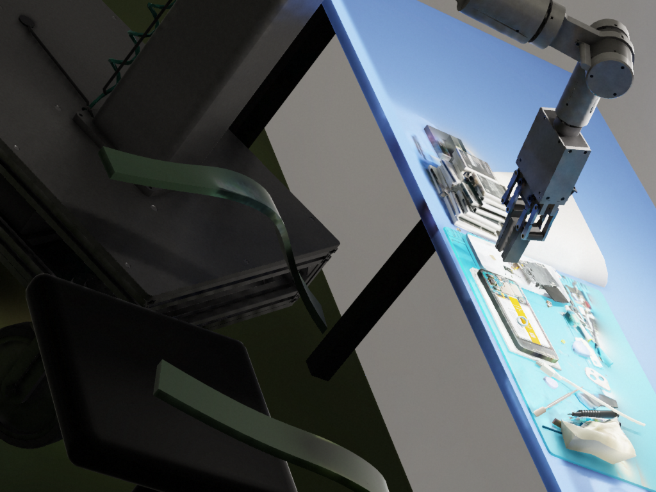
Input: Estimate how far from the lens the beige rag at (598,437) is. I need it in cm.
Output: That's 296 centimeters.
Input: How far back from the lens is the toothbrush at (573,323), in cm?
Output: Around 325 centimeters.
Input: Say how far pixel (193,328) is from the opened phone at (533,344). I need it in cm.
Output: It's about 47 centimeters.
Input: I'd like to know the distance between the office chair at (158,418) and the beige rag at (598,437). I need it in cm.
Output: I'd say 56 centimeters.
